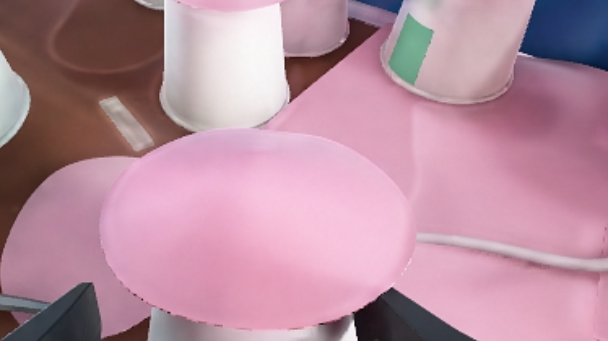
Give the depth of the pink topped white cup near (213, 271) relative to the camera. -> The depth is 0.095 m.
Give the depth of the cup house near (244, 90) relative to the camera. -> The depth is 0.239 m.
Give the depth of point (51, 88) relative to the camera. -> The depth is 0.266 m.
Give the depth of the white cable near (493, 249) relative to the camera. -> The depth is 0.209 m.
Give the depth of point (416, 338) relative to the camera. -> The depth is 0.083 m.
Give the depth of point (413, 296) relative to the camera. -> The depth is 0.195 m.
